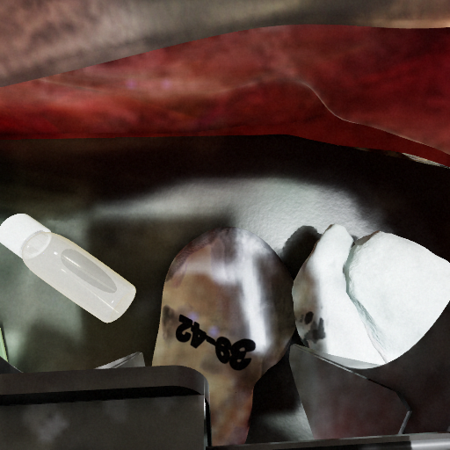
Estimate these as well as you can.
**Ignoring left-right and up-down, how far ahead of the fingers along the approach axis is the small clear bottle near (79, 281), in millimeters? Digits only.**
43

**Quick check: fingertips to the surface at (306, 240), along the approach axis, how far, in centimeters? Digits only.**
6.5

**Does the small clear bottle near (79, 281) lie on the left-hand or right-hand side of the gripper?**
left

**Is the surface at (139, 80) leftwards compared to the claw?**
Yes

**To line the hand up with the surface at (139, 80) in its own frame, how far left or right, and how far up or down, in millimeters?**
left: 30 / up: 125

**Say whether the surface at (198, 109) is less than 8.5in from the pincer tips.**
Yes

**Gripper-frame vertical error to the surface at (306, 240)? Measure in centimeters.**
up: 2.8

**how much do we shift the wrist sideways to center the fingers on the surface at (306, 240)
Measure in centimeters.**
right: 6.1

